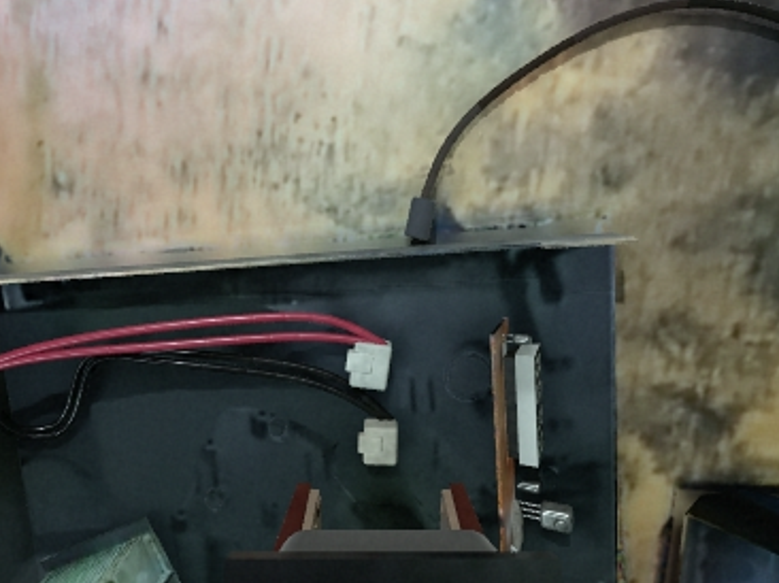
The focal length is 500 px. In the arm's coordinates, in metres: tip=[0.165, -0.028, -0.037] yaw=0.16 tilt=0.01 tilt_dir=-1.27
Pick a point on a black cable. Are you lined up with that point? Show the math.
Black cable: at (416, 211)
Going straight down, the gripper lands at: (378, 442)
Offset right in the image: about 0.012 m
Offset up in the image: about 0.077 m
Image right, in the arm's axes = (cos(yaw), sin(yaw)) = (cos(0.16), sin(0.16)) = (0.987, 0.159)
Image up, in the arm's axes = (-sin(yaw), cos(yaw)) = (-0.159, 0.987)
Move = offset right * image right + offset up * image up = 0.012 * (0.987, 0.159) + 0.077 * (-0.159, 0.987) = (0.000, 0.078) m
Target = tip + move = (0.165, -0.028) + (0.000, 0.078) = (0.165, 0.050) m
Distance to move = sqrt(0.000^2 + 0.078^2) = 0.078 m
Lined up (within 0.02 m)? 0.078 >= 0.02, so no
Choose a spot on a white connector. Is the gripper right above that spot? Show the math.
White connector: at (369, 375)
Going straight down, the gripper lands at: (378, 442)
Offset right in the image: about -0.003 m
Offset up in the image: about 0.023 m
Image right, in the arm's axes = (cos(yaw), sin(yaw)) = (cos(0.16), sin(0.16)) = (0.987, 0.159)
Image up, in the arm's axes = (-sin(yaw), cos(yaw)) = (-0.159, 0.987)
Move = offset right * image right + offset up * image up = -0.003 * (0.987, 0.159) + 0.023 * (-0.159, 0.987) = (-0.007, 0.022) m
Target = tip + move = (0.165, -0.028) + (-0.007, 0.022) = (0.158, -0.006) m
Distance to move = sqrt((-0.007)^2 + 0.022^2) = 0.023 m
Lined up (within 0.02 m)? 0.023 >= 0.02, so no
